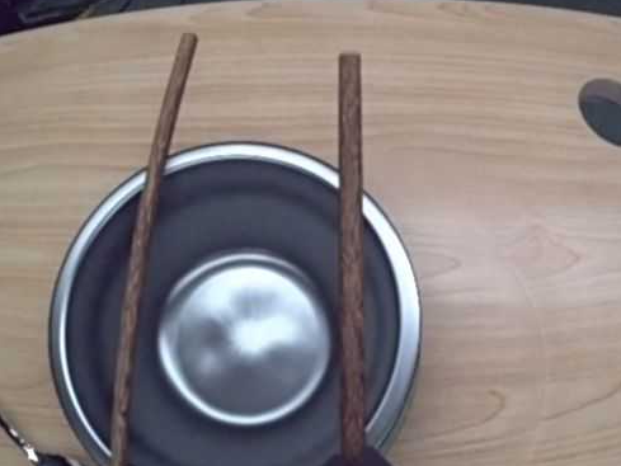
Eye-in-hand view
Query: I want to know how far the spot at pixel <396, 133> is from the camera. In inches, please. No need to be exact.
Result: Roughly 10 in
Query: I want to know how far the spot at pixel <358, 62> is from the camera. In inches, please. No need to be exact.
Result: Roughly 6 in
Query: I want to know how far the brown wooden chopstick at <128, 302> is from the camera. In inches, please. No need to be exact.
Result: Roughly 6 in
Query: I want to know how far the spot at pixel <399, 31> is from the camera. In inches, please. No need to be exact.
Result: Roughly 11 in
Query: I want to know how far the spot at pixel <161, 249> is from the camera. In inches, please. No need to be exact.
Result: Roughly 8 in
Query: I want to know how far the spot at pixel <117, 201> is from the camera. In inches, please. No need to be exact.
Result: Roughly 7 in
